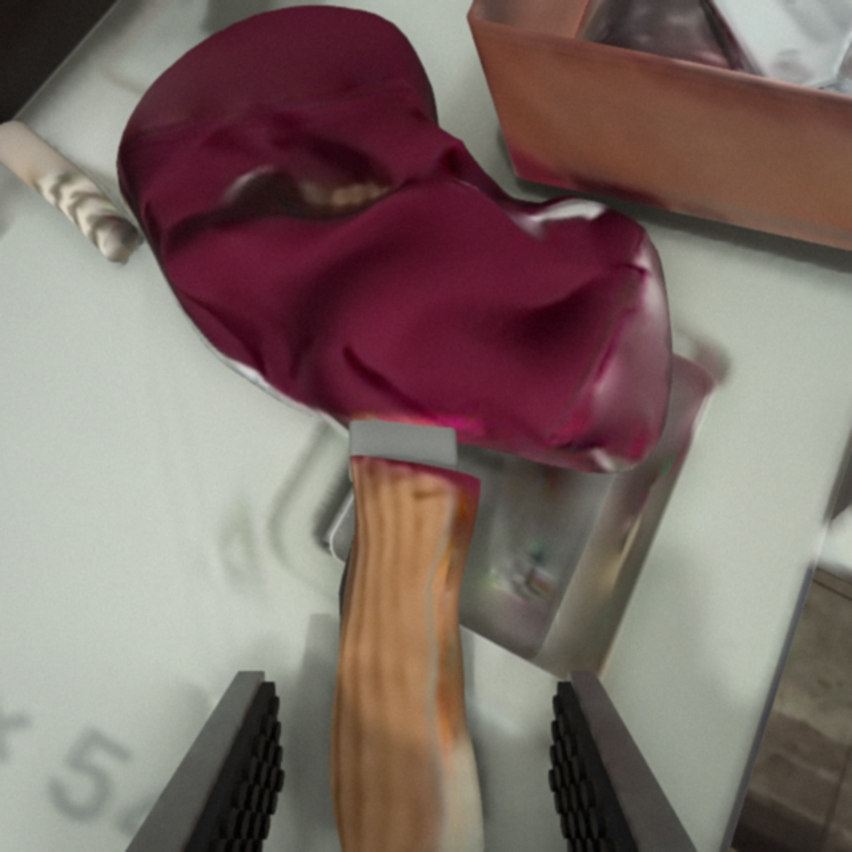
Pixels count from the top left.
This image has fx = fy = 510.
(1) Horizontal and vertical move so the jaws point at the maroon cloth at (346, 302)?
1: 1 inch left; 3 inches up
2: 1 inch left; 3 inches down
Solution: 1
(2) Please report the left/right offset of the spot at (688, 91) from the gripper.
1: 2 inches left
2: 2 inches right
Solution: 2
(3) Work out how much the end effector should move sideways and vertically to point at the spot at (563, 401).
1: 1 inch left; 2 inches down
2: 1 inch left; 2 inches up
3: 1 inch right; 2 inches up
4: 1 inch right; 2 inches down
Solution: 3
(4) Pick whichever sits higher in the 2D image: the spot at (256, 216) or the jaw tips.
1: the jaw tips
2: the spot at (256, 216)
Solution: 2
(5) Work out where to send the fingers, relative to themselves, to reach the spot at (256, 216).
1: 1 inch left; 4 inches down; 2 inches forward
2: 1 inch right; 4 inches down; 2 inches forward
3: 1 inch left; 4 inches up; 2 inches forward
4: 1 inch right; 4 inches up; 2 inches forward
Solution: 3
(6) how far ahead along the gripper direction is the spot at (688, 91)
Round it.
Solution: 1 inch
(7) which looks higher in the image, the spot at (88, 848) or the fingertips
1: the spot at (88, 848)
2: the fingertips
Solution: 2
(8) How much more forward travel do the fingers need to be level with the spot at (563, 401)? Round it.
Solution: 1 inch
